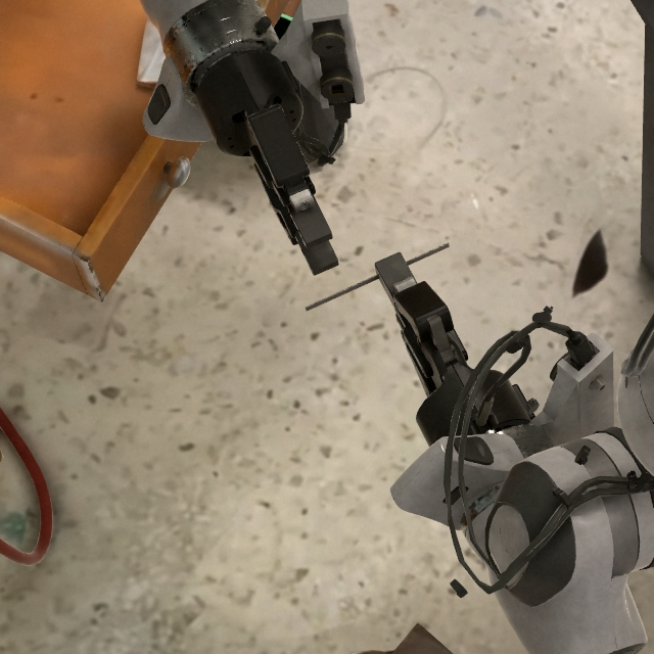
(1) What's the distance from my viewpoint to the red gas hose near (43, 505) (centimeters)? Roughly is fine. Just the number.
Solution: 258
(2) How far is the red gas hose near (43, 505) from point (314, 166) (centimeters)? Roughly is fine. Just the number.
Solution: 53
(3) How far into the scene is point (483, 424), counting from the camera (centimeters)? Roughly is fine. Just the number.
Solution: 161
